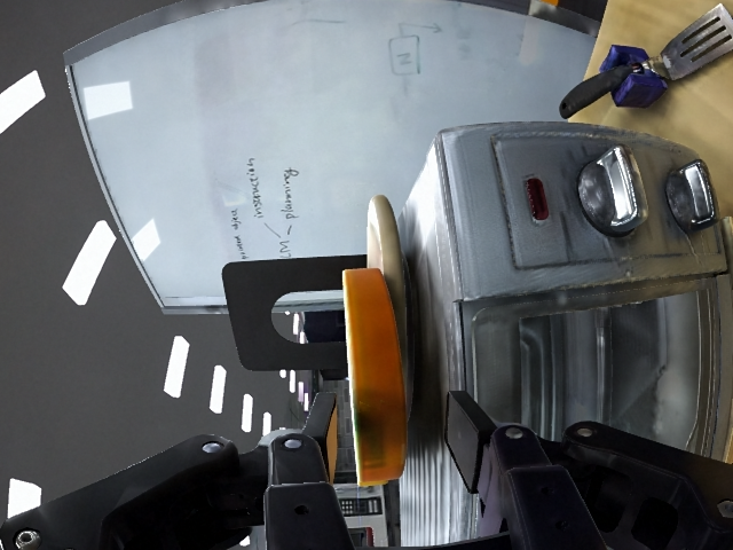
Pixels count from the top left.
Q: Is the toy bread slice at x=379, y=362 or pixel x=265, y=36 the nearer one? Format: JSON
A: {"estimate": "toy bread slice at x=379, y=362"}
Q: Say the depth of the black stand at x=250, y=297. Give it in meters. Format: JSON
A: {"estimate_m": 0.286}
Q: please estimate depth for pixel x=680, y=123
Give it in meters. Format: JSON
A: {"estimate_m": 0.166}
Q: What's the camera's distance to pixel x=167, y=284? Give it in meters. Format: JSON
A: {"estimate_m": 1.106}
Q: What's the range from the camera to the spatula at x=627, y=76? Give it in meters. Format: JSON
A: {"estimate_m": 0.183}
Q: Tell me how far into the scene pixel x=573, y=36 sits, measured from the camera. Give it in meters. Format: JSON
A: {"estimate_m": 0.586}
